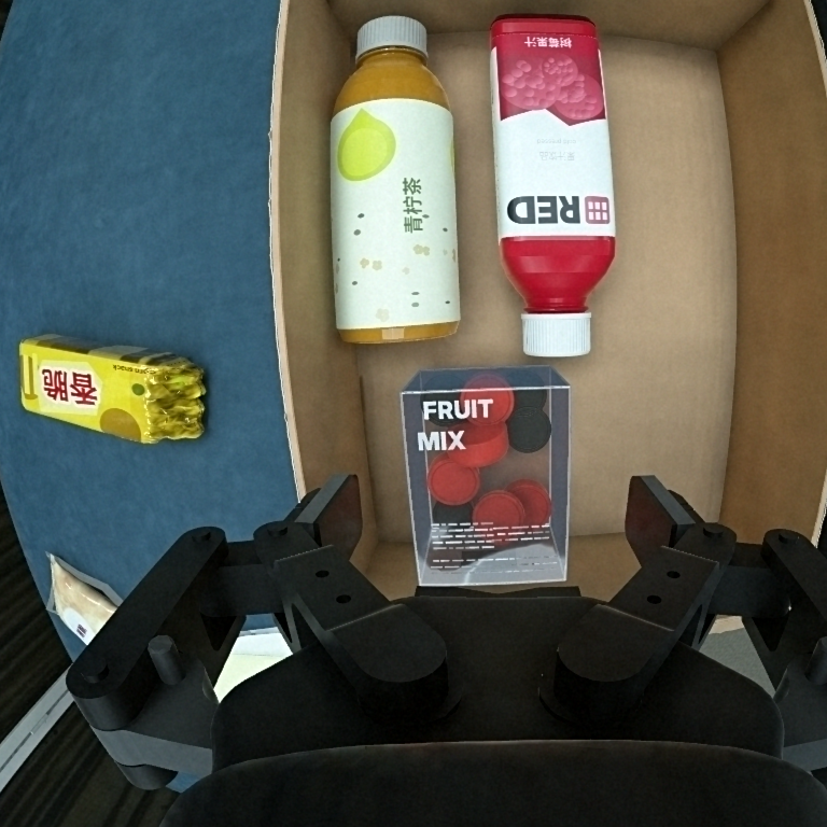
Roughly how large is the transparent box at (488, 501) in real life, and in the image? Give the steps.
Actual size ≈ 12.0 cm
Opposite edges: (484, 367), (492, 584)
Apparent size = √((492 - 484)² + (584 - 367)²) = 217 px
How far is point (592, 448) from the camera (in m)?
0.31
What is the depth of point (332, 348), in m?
0.24
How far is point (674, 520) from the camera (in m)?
0.11
